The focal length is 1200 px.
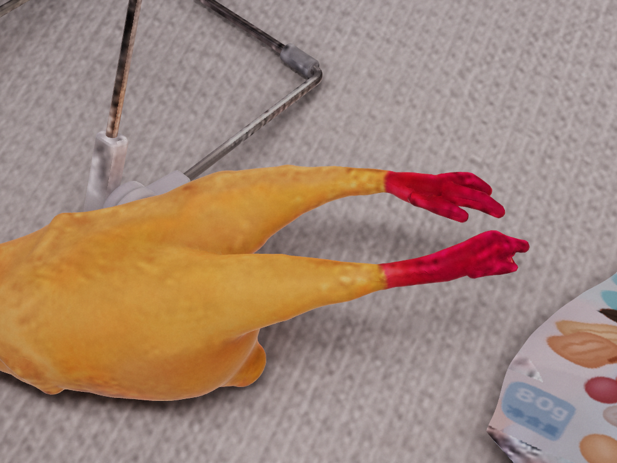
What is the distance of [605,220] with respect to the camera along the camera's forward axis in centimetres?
49.3

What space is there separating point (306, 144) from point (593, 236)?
12.9cm

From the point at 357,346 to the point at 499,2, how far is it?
19.6 centimetres

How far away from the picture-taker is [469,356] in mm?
462

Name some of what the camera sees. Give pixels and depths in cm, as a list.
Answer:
- orange rubber chicken [197,277]: 41.1 cm
- silver wire stand [108,144]: 45.1 cm

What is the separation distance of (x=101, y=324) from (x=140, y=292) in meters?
0.02

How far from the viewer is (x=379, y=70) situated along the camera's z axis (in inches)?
21.57

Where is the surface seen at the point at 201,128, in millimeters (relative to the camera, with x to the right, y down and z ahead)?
(-48, -46, 535)

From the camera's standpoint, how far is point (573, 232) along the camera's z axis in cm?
49.1

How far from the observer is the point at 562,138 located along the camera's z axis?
0.52m

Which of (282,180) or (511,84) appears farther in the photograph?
(511,84)

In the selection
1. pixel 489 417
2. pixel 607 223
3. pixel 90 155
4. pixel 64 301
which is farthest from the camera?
pixel 90 155

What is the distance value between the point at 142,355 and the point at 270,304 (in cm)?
4.9

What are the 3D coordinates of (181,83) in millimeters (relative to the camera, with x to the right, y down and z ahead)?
(-58, -68, 552)

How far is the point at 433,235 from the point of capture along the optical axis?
0.49 m

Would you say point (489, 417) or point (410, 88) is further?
point (410, 88)

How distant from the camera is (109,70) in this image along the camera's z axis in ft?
1.83

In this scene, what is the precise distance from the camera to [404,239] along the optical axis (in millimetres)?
494
